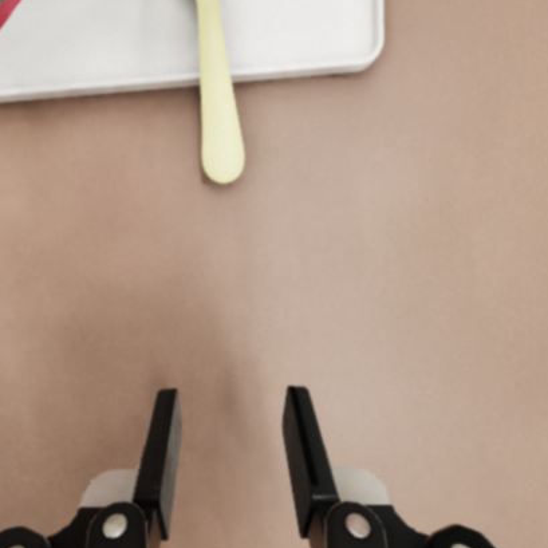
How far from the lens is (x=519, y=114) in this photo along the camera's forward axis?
23.7 centimetres

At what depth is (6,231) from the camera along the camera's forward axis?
187 mm

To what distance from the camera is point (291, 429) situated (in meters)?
0.094

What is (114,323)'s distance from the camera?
0.623 feet

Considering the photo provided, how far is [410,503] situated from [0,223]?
12.19 inches

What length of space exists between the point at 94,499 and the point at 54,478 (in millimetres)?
171

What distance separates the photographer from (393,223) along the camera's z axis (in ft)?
0.724

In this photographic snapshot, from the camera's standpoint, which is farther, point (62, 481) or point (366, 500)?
point (62, 481)

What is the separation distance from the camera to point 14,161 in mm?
192

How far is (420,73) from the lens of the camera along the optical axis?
0.231 metres

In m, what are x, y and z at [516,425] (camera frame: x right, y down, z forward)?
(0.146, 0.102, 0.220)

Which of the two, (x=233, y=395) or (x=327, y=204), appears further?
(x=327, y=204)

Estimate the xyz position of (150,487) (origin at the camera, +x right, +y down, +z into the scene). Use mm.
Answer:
(-30, 51, 65)

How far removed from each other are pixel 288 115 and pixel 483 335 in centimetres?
17.4

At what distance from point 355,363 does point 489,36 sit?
193 mm

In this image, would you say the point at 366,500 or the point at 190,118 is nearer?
the point at 366,500

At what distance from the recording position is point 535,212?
23.3cm
